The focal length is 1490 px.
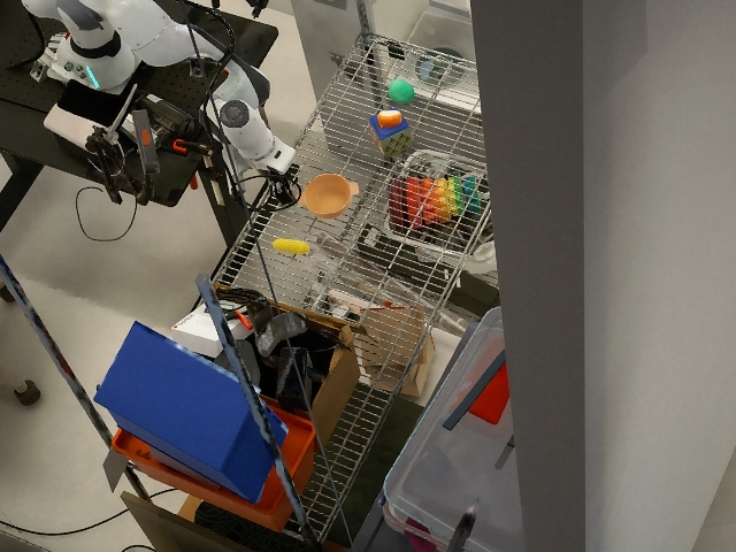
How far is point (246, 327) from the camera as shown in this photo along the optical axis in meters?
3.22

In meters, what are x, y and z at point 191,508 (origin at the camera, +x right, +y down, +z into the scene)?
(-0.451, 0.594, 3.801)

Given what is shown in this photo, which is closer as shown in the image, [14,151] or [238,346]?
[238,346]

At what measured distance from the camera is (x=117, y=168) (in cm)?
377.5

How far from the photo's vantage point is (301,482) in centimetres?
325.8

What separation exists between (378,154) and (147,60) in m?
1.37

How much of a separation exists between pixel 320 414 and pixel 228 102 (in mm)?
724

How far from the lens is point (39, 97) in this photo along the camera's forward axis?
391.2cm

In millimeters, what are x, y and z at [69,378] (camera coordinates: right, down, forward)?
(-615, 212, 3064)

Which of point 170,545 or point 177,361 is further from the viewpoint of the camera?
point 170,545

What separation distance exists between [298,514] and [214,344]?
0.40m

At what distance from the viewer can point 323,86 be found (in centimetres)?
436.4

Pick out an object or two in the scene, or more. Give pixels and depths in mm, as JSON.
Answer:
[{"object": "blue plastic bin", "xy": [148, 386], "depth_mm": 2922}, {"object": "peach bowl", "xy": [328, 191], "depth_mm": 3700}]

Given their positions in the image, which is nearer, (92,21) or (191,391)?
(191,391)

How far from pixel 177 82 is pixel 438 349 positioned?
0.98 meters

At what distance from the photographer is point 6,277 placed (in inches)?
106.84

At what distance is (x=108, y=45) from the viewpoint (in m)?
3.73

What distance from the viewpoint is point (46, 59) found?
3.92 m
